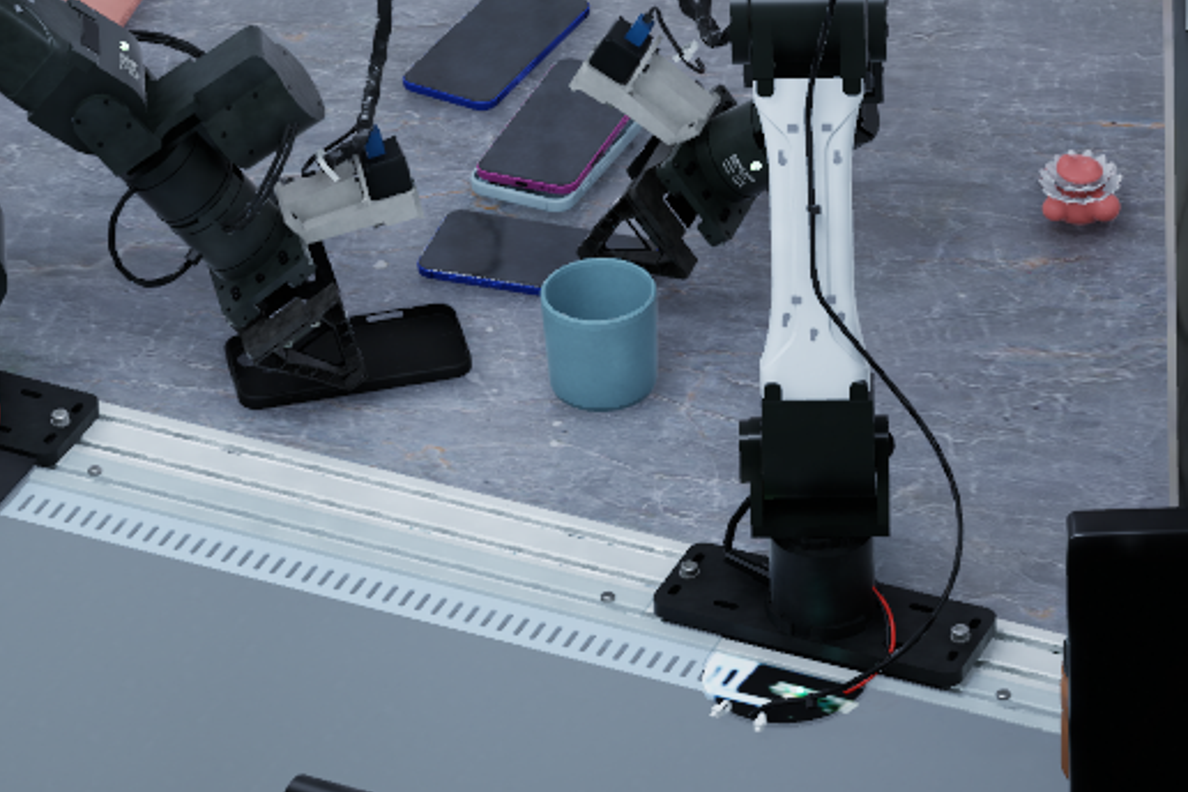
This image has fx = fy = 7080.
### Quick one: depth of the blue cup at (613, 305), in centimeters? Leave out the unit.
447

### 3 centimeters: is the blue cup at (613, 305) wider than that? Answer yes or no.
Yes.

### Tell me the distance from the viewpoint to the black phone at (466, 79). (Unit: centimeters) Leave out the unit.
477

